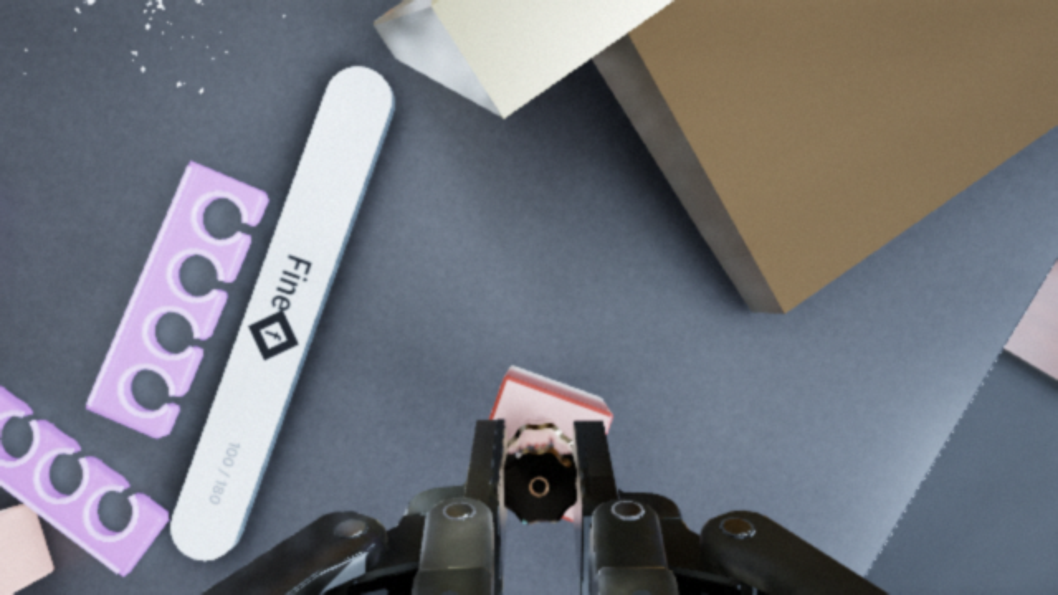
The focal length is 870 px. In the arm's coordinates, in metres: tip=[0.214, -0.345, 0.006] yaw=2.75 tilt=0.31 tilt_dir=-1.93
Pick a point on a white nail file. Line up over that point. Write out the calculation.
White nail file: pixel (311, 233)
Spot straight below the gripper: (538, 442)
Error right in the picture ≈ -0.077 m
Error up in the picture ≈ 0.060 m
Picture right, in the arm's axes = (cos(yaw), sin(yaw)) = (cos(2.75), sin(2.75)) = (-0.924, 0.382)
Picture up, in the arm's axes = (-sin(yaw), cos(yaw)) = (-0.382, -0.924)
Move = error right × picture right + error up × picture up = -0.077 × (-0.924, 0.382) + 0.060 × (-0.382, -0.924) = (0.048, -0.085) m
Target = tip + move = (0.214, -0.345) + (0.048, -0.085) = (0.262, -0.430) m
Distance to move = √(0.048² + (-0.085)²) = 0.098 m
Lined up before the move (within 0.02 m)? 0.098 ≥ 0.02, so no
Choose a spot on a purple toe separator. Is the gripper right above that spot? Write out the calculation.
Purple toe separator: pixel (157, 275)
Spot straight below the gripper: (538, 442)
Error right in the picture ≈ -0.128 m
Error up in the picture ≈ 0.046 m
Picture right, in the arm's axes = (cos(yaw), sin(yaw)) = (cos(2.75), sin(2.75)) = (-0.924, 0.382)
Picture up, in the arm's axes = (-sin(yaw), cos(yaw)) = (-0.382, -0.924)
Move = error right × picture right + error up × picture up = -0.128 × (-0.924, 0.382) + 0.046 × (-0.382, -0.924) = (0.101, -0.091) m
Target = tip + move = (0.214, -0.345) + (0.101, -0.091) = (0.315, -0.436) m
Distance to move = √(0.101² + (-0.091)²) = 0.136 m
Lined up (within 0.02 m)? 0.136 ≥ 0.02, so no
